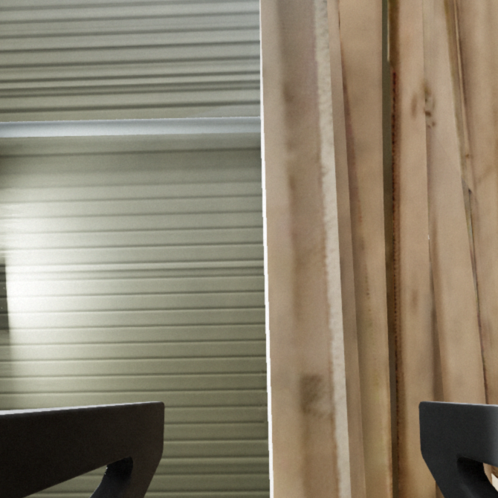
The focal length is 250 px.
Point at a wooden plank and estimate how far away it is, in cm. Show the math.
Pixel: (296, 127)
Edge pixels: (264, 270), (339, 268)
Span in the image = √((339 − 264)² + (270 − 268)²) = 75 px
Physical span ≈ 2.4 cm
Distance from the camera = focal length × physical span ÷ span in the image = 250 × 2.4 ÷ 75 = 8.0 cm
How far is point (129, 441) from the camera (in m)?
0.053
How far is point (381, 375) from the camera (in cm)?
12.7
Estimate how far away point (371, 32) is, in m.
0.121
